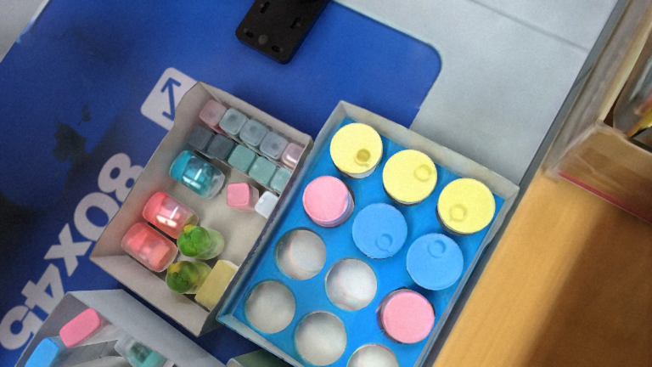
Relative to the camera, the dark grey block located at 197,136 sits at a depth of 498 millimetres.
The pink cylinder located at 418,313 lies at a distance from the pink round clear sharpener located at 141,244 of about 270 millimetres.
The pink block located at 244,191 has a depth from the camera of 478 millimetres.
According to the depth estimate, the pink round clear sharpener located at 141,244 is 484 millimetres from the camera.
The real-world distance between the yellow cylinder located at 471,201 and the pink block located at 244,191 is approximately 210 millimetres.
